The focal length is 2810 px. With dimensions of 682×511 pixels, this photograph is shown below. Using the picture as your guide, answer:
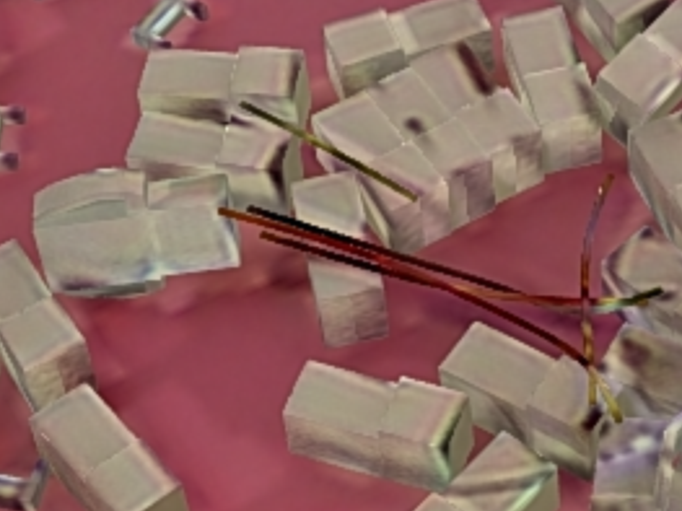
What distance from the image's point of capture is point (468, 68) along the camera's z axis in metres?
0.424

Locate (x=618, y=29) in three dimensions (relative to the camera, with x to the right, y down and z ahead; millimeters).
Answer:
(42, -34, 426)

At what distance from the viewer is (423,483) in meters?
0.388

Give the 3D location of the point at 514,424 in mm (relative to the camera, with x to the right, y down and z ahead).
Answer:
(24, 23, 389)

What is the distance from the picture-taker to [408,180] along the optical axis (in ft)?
1.342

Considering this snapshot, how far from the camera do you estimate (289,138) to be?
0.416 m

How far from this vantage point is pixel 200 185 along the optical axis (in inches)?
15.96

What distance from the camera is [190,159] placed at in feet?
1.371

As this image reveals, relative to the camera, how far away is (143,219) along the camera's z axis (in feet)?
1.320

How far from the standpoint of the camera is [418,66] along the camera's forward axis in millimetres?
425

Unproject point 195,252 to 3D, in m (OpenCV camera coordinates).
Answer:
(-0.021, 0.000, 0.408)

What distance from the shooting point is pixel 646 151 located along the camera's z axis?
16.17 inches
